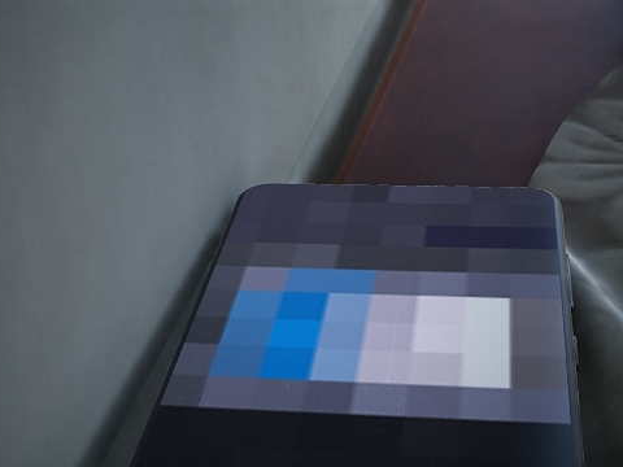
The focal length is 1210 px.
Distance from camera to point <405, 196> minus distance to point <136, 103>: what is it (mm)? Point <405, 196> sits 60 mm further back.
What's the distance to point <388, 238> from the camera position (mm)? The depth is 269 mm.
is point <160, 23> more distant from the lens than point <357, 117> Nope
How far off is point <528, 401> from whoever took this picture (mm)? About 215 mm.
How much distance separates the camera from point <14, 283> (mm)? About 179 mm.
how far away is point <388, 238> from point <357, 117>
(in mm) Roughly 190 mm.
Point <14, 283> to point <160, 23>, how far (mm)? I'd say 76 mm.
